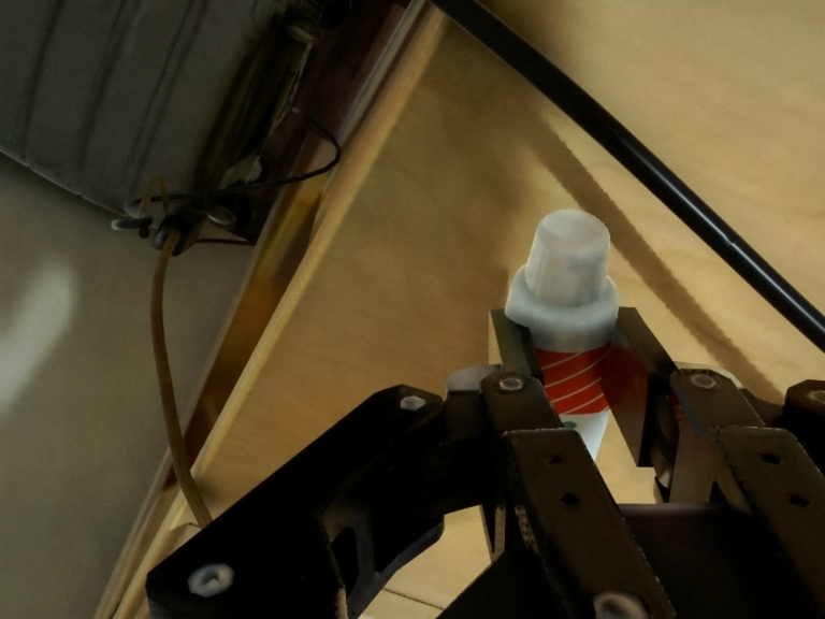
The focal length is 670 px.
Measured sideways from the fingers, the position of the brown cord seen at <175, 233> is 7.0 inches left.
For the fingertips to be even with the brown cord seen at <175, 233>, the arm must advance 8.7 inches.
